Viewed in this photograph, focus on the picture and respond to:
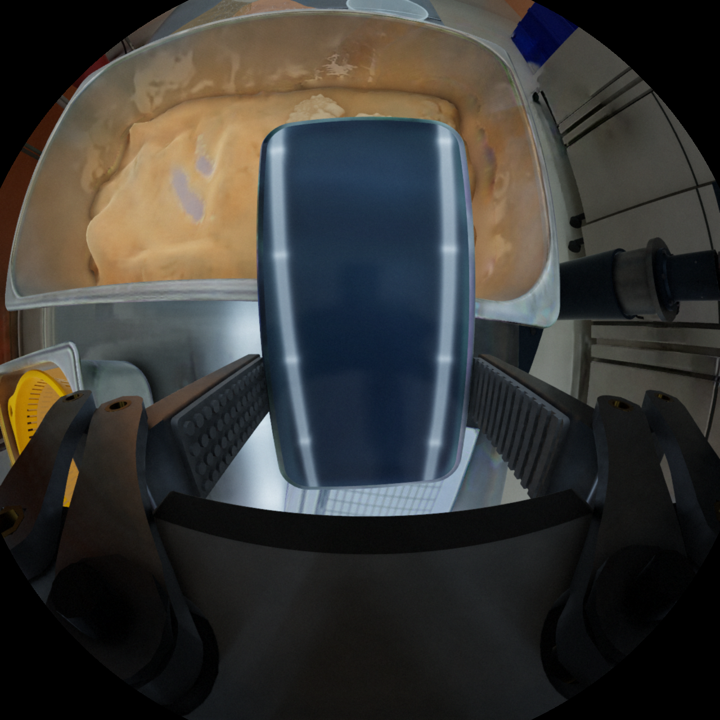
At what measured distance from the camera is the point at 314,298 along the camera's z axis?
0.086m

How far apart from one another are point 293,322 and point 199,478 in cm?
5.6

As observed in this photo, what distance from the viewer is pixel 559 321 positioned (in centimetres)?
123.7

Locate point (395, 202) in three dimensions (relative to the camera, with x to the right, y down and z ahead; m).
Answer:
(0.011, -0.051, 0.079)

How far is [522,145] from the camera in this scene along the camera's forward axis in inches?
5.86

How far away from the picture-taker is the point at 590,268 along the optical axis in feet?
1.365

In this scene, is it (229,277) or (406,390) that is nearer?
(406,390)

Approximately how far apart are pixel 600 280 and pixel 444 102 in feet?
1.472

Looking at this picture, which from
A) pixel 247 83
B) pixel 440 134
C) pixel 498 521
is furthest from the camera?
pixel 247 83

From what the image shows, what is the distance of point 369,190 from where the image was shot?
78 millimetres

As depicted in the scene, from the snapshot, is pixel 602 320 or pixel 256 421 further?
pixel 602 320

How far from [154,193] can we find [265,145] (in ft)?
1.040

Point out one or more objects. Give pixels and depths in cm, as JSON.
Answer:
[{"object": "large steel pan", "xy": [399, 62], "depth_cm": 17.5}, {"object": "dark blue phone", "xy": [401, 329], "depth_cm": 8.9}, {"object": "yellow plastic strainer", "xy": [55, 382], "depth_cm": 14.3}]

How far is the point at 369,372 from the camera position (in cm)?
9.2

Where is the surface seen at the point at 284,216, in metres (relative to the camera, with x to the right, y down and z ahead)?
(-0.025, -0.047, 0.079)

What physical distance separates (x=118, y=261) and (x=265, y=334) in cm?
29.2

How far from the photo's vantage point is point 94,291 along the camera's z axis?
0.396 ft

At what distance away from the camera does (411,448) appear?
0.100 metres
